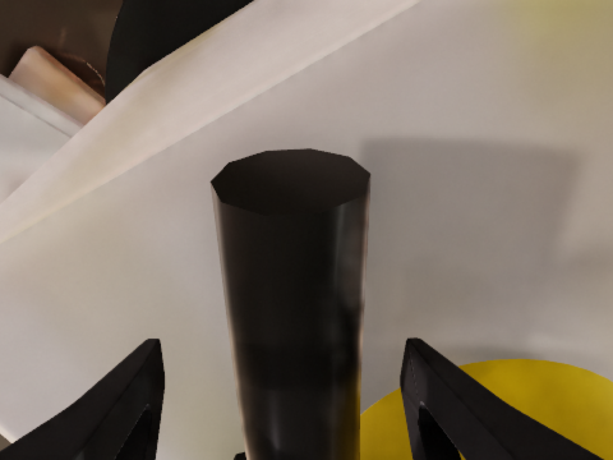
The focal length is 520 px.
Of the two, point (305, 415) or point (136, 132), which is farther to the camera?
point (136, 132)

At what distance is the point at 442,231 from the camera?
137 mm

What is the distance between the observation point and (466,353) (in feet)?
0.518

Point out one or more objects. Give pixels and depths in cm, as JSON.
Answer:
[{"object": "black cylinder", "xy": [291, 304], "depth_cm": 9.4}]

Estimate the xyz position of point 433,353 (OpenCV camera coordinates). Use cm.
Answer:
(2.6, 2.6, 11.0)

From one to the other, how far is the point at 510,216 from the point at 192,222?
0.081m

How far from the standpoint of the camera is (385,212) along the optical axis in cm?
13.4

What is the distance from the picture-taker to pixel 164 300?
143 mm

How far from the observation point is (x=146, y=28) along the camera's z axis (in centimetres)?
41.9

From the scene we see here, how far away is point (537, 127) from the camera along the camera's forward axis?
0.411 ft

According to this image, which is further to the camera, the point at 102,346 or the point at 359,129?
the point at 102,346

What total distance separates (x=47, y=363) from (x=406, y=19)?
0.451 ft

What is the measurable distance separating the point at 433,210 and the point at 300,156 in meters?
0.045

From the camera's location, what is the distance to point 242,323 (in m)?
0.101

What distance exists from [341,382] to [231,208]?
4.6 cm

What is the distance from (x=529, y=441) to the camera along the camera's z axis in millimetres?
77

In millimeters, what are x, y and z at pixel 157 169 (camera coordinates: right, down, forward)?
(-36, -15, 125)

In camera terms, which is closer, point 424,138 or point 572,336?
point 424,138
